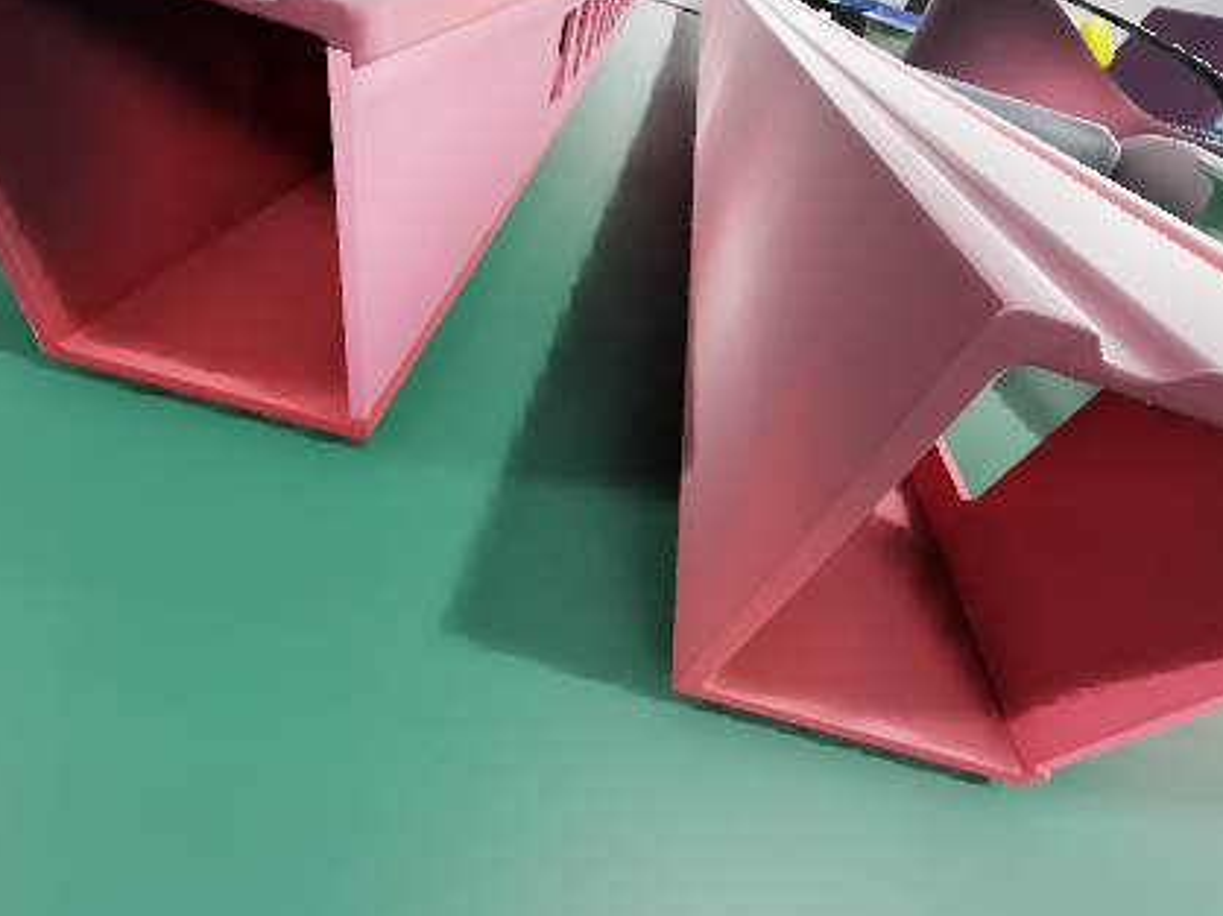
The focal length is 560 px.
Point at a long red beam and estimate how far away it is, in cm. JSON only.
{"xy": [855, 302], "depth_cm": 4.6}
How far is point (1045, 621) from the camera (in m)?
0.069
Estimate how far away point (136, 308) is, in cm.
8.6
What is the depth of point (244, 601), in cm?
6.4
